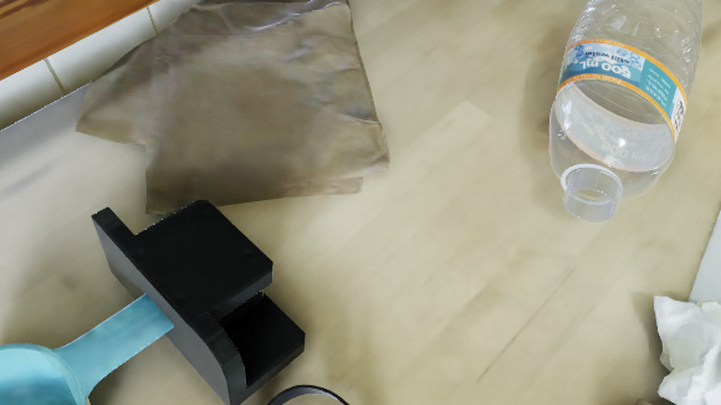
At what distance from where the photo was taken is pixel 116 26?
0.45 metres

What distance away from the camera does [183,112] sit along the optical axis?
365 millimetres

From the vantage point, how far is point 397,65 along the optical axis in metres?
0.40

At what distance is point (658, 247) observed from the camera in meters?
0.32

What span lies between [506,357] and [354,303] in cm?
7.8

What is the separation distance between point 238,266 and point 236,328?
0.117ft

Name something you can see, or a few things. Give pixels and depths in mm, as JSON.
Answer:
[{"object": "brown paper", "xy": [269, 65], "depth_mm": 394}, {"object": "black band", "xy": [290, 395], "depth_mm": 259}]

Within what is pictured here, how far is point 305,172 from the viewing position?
34.8 cm

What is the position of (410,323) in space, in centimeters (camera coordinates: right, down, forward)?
(2.5, 6.0, 29.2)

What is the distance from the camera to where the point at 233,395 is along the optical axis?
253 mm

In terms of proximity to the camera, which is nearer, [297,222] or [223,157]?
[297,222]

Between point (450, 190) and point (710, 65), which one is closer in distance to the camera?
point (450, 190)

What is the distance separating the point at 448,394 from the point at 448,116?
17.7cm

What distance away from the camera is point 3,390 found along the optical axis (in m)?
0.27

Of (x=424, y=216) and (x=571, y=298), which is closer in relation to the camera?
(x=571, y=298)

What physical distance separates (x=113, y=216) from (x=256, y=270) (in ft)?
0.23

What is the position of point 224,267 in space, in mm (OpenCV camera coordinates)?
(-59, 28, 260)

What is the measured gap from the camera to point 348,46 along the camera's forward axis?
0.41 m
